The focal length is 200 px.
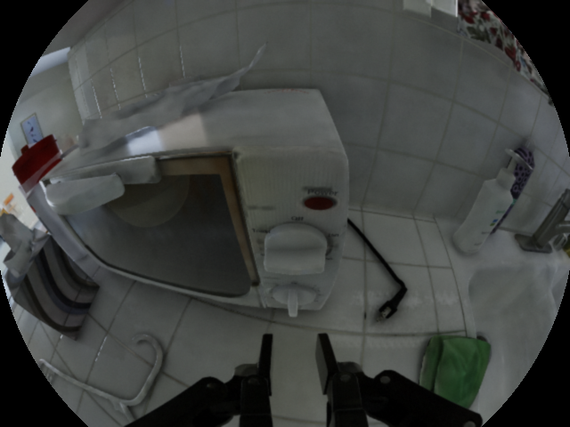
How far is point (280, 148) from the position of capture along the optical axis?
8.6cm

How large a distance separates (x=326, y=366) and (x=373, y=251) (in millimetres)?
231

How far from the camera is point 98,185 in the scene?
79 mm

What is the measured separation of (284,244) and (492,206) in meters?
0.331

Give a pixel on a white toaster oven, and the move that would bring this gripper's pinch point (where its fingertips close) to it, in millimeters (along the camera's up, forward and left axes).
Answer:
[154, 214], offset (85, 12, 101)

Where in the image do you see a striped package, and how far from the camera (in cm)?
(77, 293), 17.0 cm

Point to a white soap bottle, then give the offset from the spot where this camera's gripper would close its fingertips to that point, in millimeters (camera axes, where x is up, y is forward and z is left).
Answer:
(484, 214), offset (83, 96, -313)

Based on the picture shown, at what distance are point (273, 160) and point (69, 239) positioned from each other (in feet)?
1.443

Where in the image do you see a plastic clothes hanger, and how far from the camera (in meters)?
[155,373], 0.144 meters

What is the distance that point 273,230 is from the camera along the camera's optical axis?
4.55 inches

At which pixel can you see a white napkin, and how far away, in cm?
(139, 115), 12.8 cm

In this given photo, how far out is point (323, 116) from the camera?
0.128 metres

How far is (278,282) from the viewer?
16.3cm

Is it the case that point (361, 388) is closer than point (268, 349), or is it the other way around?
point (361, 388)

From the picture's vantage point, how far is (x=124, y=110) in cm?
13.5

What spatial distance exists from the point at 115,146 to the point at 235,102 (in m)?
0.124

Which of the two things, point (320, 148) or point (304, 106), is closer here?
point (320, 148)

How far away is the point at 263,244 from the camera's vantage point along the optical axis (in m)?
0.129

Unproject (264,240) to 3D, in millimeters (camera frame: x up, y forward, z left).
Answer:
(-17, 126, 13)

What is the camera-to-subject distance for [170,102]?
0.499ft

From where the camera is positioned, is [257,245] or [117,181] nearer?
[117,181]

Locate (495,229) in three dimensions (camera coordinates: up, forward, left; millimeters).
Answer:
(-35, 272, -478)
